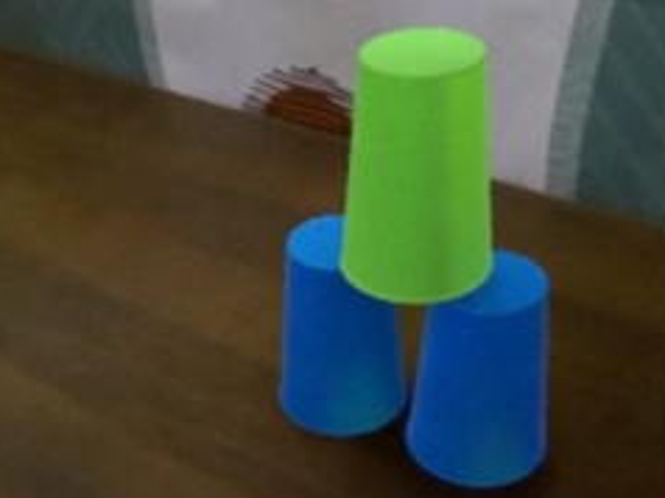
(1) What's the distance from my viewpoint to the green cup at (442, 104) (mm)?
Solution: 292 millimeters
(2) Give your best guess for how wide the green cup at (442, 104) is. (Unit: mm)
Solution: 48 millimeters
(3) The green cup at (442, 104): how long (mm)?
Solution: 96 millimeters
